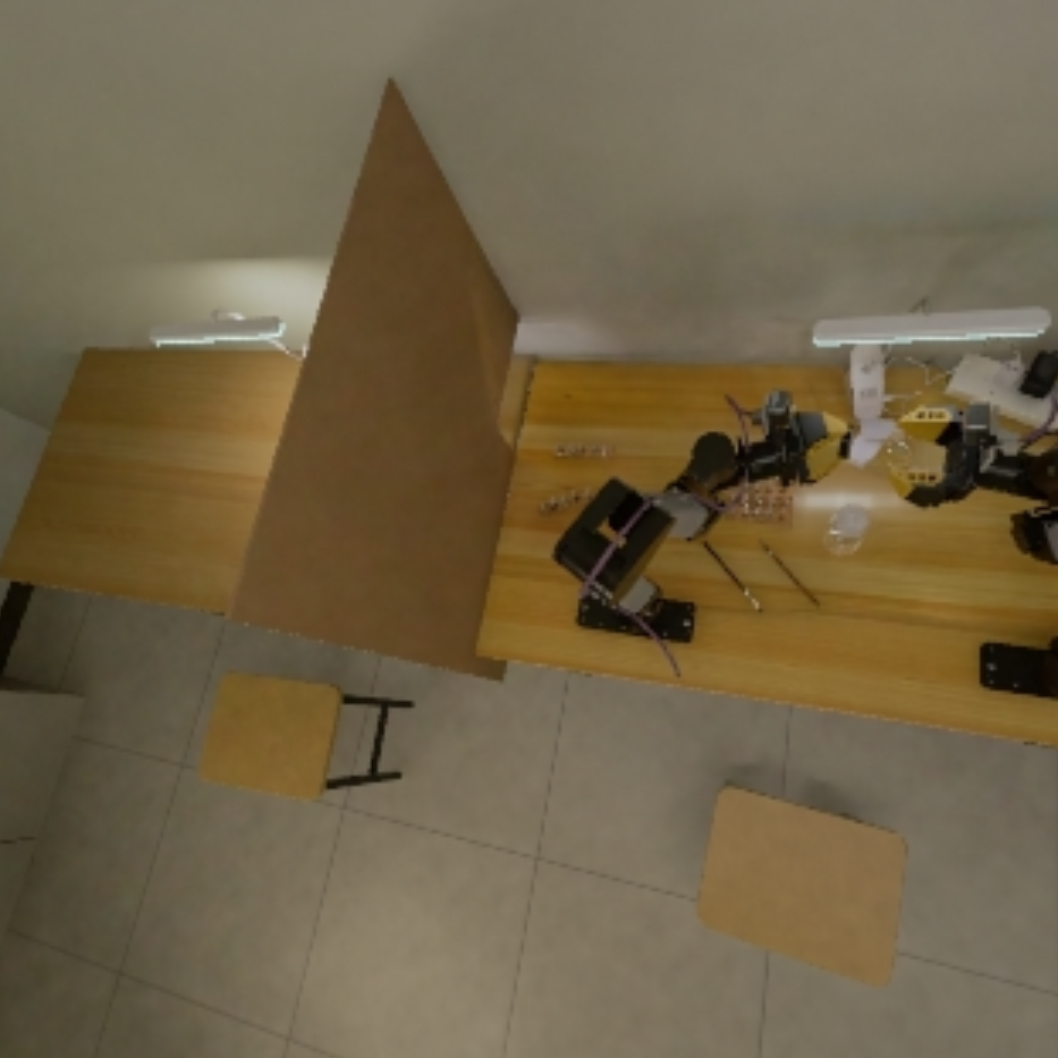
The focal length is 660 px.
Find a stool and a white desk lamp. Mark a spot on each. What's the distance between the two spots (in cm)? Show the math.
Stool: at (814, 879), depth ~ 121.4 cm
White desk lamp: at (1005, 324), depth ~ 78.4 cm
Difference in the image plane ~ 88.8 cm
Depth difference = 121.4 - 78.4 = 43.0 cm
Total distance = sqrt(difference in the image plane**2 + depth difference**2) = sqrt(88.8**2 + 43.0**2) = 98.7 cm
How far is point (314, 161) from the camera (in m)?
0.928
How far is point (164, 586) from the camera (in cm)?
140.2
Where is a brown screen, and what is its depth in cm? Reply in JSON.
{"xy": [365, 535], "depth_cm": 80.8}
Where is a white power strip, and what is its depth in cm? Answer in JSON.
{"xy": [978, 386], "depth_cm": 107.5}
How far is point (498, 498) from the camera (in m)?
1.222
